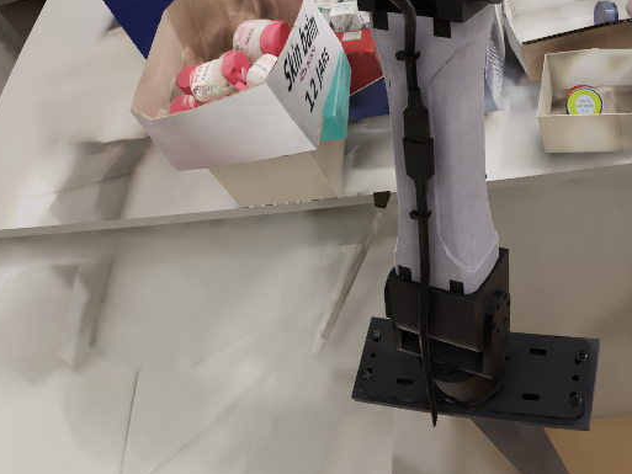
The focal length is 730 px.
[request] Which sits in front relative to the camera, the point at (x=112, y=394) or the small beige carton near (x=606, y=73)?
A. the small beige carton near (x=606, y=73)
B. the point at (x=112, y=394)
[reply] A
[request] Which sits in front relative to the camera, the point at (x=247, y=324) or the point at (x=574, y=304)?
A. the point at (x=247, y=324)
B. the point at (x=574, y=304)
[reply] A
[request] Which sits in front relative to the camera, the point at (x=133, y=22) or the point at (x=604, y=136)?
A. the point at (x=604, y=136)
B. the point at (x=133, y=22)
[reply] A
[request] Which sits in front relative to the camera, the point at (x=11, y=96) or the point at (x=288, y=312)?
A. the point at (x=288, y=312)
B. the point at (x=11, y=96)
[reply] A
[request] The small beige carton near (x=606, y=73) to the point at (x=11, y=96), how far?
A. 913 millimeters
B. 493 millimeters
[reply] A
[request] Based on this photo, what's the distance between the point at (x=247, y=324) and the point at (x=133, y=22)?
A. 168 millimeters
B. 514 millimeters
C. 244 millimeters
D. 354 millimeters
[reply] D
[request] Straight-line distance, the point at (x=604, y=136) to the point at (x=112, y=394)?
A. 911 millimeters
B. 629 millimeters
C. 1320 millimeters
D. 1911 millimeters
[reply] B
